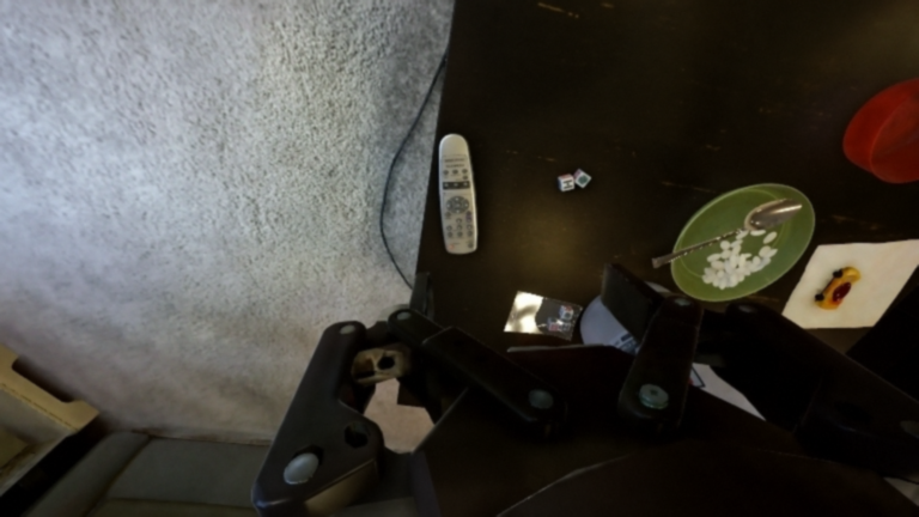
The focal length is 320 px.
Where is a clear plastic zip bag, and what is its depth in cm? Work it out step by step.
Location: (557, 321)
Endpoints: (511, 310), (574, 325)
Size in pixels = √((574 − 511)² + (325 − 310)²) = 65 px
Actual size ≈ 10.8 cm
Depth = focal length × actual size ÷ size in pixels = 320 × 10.8 ÷ 65 = 53.2 cm
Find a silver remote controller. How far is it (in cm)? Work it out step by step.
Location: (462, 205)
Endpoints: (453, 133), (461, 253)
Size in pixels = √((461 − 453)² + (253 − 133)²) = 120 px
Actual size ≈ 16.5 cm
Depth = focal length × actual size ÷ size in pixels = 320 × 16.5 ÷ 120 = 44.0 cm
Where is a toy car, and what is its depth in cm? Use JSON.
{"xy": [852, 275], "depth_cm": 48.1}
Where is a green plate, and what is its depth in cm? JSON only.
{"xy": [704, 223], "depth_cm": 45.6}
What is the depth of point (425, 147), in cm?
79.2
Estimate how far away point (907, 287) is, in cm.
51.1
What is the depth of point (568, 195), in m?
0.44
